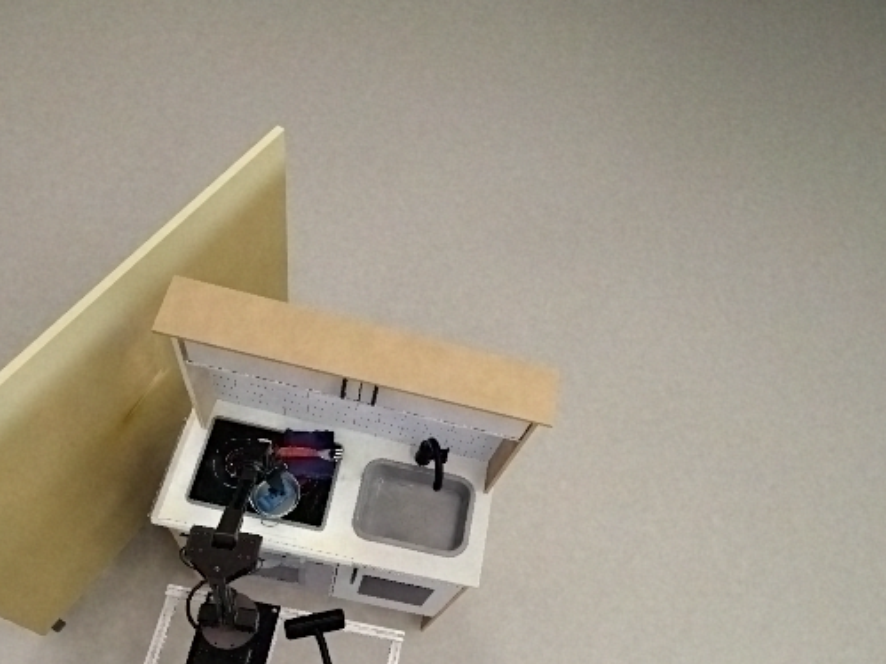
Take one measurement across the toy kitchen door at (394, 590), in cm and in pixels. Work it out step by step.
True size ≈ 26.3 cm
Edges: (335, 578), (447, 602)
Apparent size = √((447 − 335)² + (602 − 578)²) = 115 px
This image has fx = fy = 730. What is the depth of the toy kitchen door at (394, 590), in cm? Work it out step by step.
Distance = focal length × true size / apparent size = 730 × 26.3 / 115 = 166.9 cm
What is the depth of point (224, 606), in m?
1.152
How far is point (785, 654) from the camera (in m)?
2.286
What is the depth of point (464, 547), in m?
1.506
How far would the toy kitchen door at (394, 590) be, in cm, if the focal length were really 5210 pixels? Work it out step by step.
Distance = focal length × true size / apparent size = 5210 × 26.3 / 115 = 1191.5 cm
